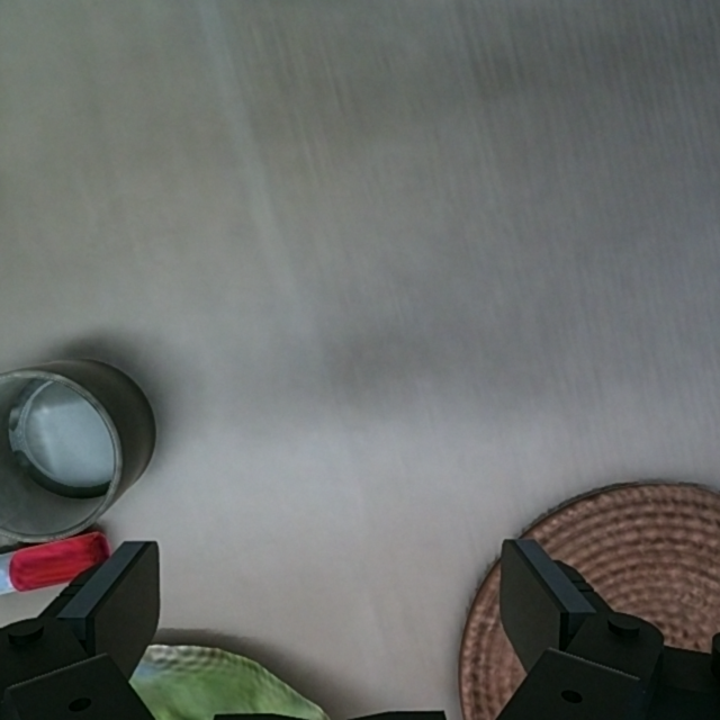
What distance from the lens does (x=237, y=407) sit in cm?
23.9

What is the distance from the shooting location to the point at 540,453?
0.24 m

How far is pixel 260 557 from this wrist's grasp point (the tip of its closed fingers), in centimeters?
10.9

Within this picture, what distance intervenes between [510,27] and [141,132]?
0.14m

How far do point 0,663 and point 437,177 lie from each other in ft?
0.66

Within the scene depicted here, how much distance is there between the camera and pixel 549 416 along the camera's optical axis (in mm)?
242

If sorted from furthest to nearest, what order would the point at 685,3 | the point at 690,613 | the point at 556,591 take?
the point at 690,613
the point at 685,3
the point at 556,591

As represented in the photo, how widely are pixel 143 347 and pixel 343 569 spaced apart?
121 millimetres

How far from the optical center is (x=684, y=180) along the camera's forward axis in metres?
0.23

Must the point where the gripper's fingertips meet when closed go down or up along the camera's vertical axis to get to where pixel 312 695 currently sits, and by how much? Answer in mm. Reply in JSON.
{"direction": "down", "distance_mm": 91}

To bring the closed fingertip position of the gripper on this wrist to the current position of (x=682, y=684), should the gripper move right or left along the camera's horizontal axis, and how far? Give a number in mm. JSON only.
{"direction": "right", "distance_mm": 57}

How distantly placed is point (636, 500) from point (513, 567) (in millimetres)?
131

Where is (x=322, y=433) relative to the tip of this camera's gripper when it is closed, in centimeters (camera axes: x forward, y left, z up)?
(9.4, 0.8, 2.2)

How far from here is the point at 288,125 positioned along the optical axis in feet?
0.74

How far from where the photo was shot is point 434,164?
0.23m

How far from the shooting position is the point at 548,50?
0.23m

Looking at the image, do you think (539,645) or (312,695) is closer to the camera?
(539,645)

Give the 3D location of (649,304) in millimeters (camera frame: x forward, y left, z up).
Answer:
(238, -115, 22)

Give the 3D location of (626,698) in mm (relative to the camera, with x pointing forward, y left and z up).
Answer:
(74, -33, -42)

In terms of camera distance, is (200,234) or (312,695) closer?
(200,234)

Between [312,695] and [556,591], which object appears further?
[312,695]

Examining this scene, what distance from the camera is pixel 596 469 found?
245 millimetres

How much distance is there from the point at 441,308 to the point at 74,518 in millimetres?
154

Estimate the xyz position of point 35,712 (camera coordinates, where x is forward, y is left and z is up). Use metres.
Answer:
(0.070, 0.038, -0.041)

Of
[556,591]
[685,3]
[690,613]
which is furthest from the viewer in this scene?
[690,613]

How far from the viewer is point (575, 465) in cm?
24.5

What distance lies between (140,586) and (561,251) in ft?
0.62
